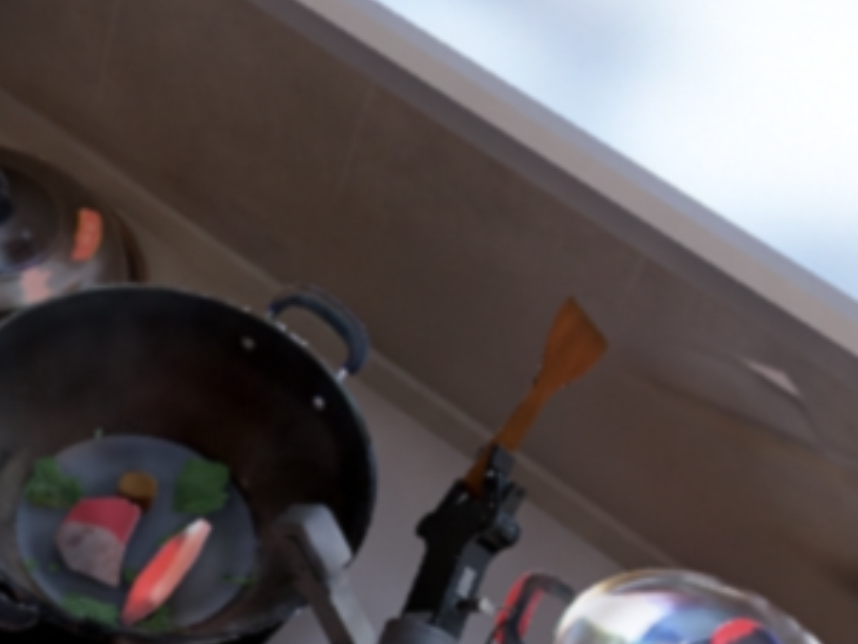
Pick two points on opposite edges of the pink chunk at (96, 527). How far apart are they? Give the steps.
True size ≈ 6.2 cm
Edge pixels: (82, 572), (105, 499)
Size in the image = sqrt((105 - 82)^2 + (572 - 499)^2) = 77 px
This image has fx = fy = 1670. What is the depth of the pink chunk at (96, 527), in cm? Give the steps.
Depth = focal length * true size / size in the image = 1670 * 6.2 / 77 = 134.5 cm
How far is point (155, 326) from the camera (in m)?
1.46
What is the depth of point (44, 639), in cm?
131.7
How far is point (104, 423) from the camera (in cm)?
145.8
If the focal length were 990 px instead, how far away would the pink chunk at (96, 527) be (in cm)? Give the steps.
Depth = focal length * true size / size in the image = 990 * 6.2 / 77 = 79.7 cm
